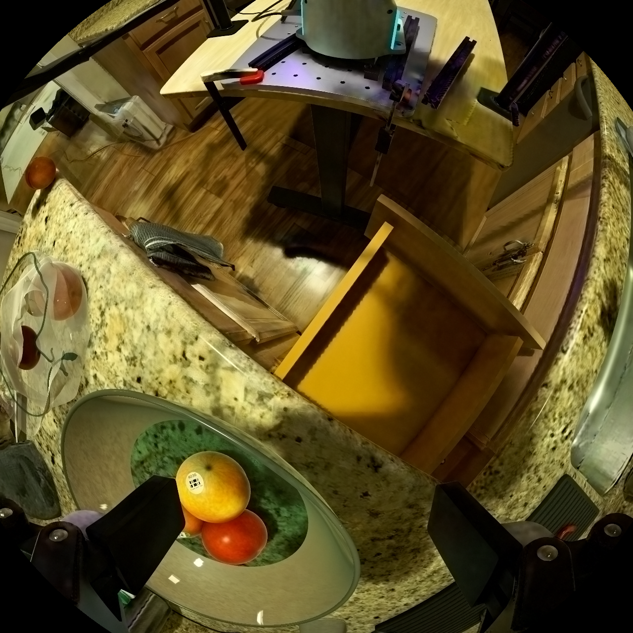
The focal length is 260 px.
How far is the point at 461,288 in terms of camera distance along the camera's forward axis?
328 millimetres

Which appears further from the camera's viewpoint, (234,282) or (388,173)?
(388,173)

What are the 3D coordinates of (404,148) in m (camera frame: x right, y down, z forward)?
(0.465, -0.891, 1.122)

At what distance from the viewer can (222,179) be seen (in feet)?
3.848

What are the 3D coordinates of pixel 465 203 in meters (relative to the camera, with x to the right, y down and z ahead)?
(0.770, -0.586, 1.101)

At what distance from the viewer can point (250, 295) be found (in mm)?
967

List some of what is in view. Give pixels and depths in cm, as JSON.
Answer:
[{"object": "yellow orange peach", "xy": [213, 498], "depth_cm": 15.4}, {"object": "hanging dish towel", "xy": [184, 263], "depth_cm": 41.4}, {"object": "air cleaner", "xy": [136, 124], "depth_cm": 100.6}]

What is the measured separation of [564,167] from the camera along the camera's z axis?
16.22 inches

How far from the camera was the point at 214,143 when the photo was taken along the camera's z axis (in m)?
1.181

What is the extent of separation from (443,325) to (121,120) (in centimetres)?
193.8

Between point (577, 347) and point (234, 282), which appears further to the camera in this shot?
point (234, 282)

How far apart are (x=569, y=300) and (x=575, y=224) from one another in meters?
0.199

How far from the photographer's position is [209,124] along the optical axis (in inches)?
46.74

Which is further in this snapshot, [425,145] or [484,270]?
[425,145]

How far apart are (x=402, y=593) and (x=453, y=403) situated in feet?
1.052

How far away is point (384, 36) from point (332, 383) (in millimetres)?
546

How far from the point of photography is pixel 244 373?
0.227 m

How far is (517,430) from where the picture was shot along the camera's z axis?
223 mm
